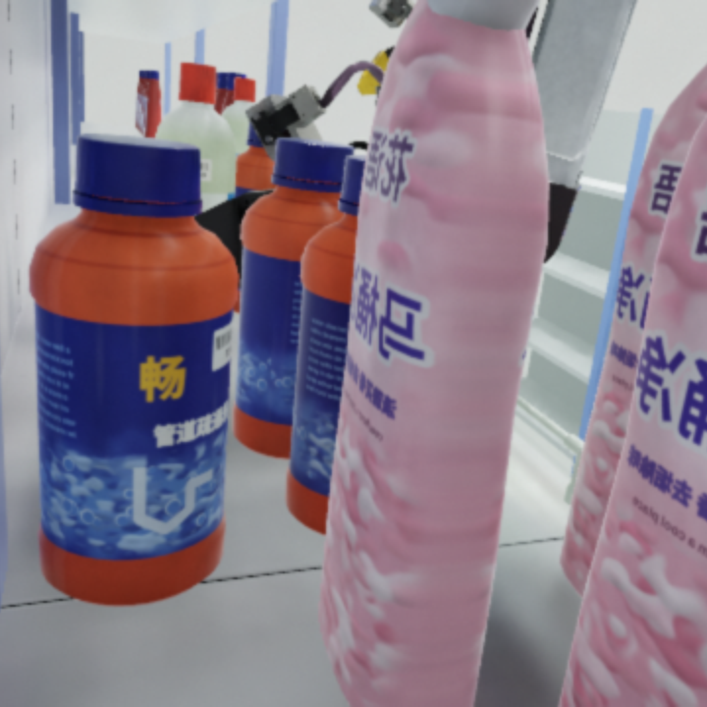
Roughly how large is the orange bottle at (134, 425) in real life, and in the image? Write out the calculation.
Physical size ≈ 16.8 cm
Edge pixels: (134, 135), (134, 606)
Size in the image = 606 − 135 = 471 px
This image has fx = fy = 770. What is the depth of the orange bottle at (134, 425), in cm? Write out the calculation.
Distance from the camera = focal length × physical size ÷ size in the image = 770 × 16.8 ÷ 471 = 27.5 cm
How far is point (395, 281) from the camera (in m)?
0.211
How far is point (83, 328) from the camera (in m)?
0.255
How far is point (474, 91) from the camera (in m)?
0.196
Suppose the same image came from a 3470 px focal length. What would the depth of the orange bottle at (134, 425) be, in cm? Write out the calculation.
Distance from the camera = focal length × physical size ÷ size in the image = 3470 × 16.8 ÷ 471 = 123.8 cm
